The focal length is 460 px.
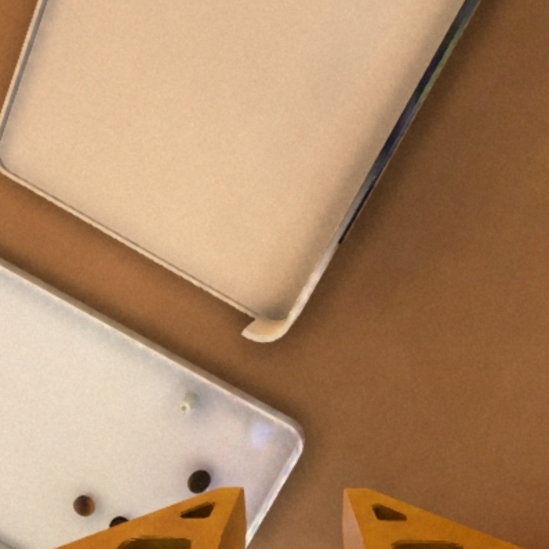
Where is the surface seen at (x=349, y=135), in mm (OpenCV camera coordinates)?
(22, -41, 141)

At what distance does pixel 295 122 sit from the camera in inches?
5.64

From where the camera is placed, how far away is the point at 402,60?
0.136 metres

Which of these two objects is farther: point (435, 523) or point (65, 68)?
point (65, 68)

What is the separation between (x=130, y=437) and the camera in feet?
0.537

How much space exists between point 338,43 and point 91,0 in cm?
7.7

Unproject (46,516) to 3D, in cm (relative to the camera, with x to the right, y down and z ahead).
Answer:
(-9.1, 9.7, 17.4)

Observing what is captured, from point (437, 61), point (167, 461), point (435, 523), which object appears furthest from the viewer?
point (167, 461)

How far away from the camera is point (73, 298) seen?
16.3cm

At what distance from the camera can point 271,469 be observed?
15.5 centimetres

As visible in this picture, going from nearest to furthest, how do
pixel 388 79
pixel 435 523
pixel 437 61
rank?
1. pixel 435 523
2. pixel 437 61
3. pixel 388 79

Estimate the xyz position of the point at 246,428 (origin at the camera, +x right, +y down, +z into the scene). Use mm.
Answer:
(-10, 54, 155)

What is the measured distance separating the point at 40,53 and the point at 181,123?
0.051 m

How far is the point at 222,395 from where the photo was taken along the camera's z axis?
15.6cm

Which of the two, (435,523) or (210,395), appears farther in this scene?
(210,395)

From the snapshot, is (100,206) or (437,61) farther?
(100,206)

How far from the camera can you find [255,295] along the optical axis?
15.0 cm

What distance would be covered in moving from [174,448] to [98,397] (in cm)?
3.4

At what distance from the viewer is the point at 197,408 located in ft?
0.518

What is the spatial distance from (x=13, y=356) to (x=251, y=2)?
5.69 inches

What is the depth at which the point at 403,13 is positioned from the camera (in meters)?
0.135

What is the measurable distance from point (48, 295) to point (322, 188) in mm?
99

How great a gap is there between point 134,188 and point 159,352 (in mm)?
55
